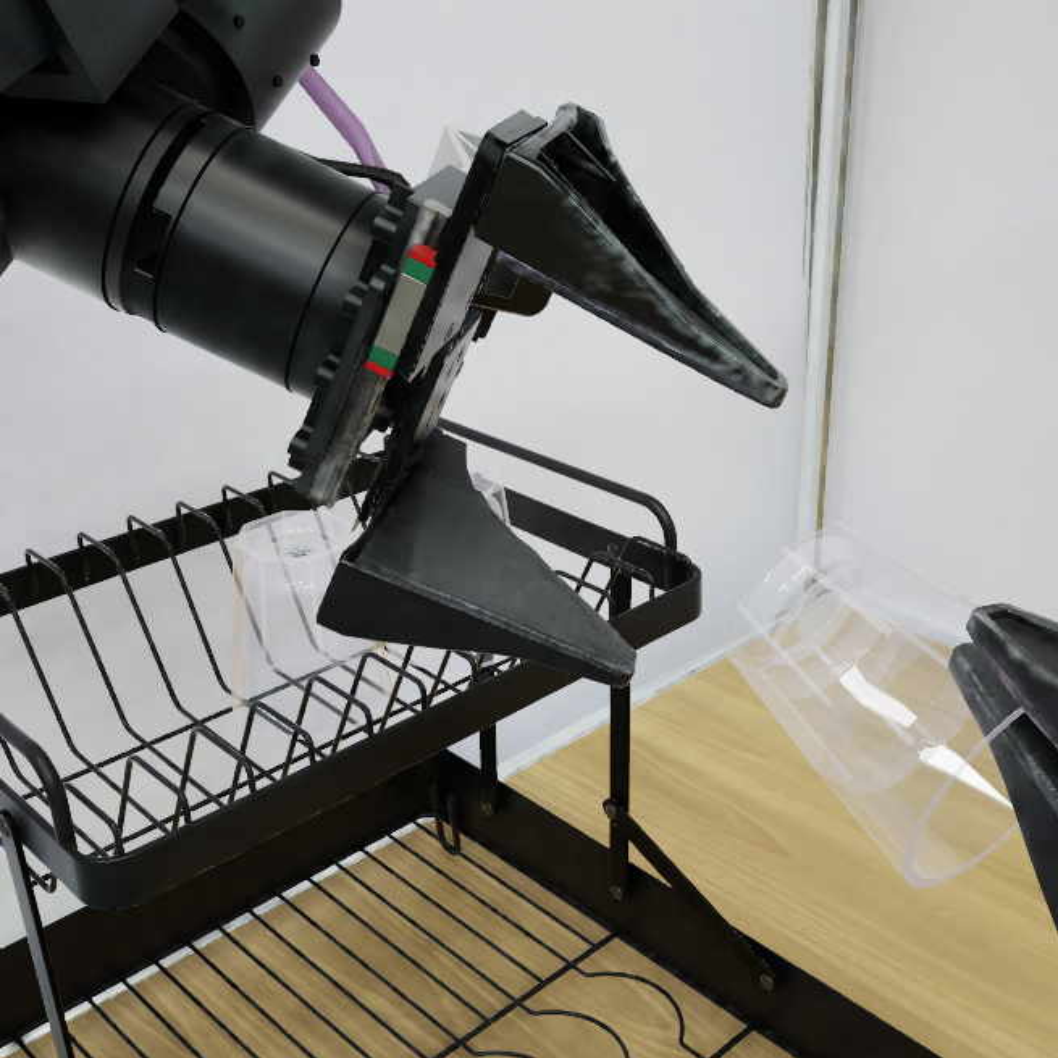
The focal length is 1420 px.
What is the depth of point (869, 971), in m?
0.724
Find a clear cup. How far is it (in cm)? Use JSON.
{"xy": [923, 747], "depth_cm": 30.5}
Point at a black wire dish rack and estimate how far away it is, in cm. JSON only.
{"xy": [769, 999], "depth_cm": 64.5}
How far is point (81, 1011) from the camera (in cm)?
72.5
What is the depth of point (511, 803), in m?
0.746
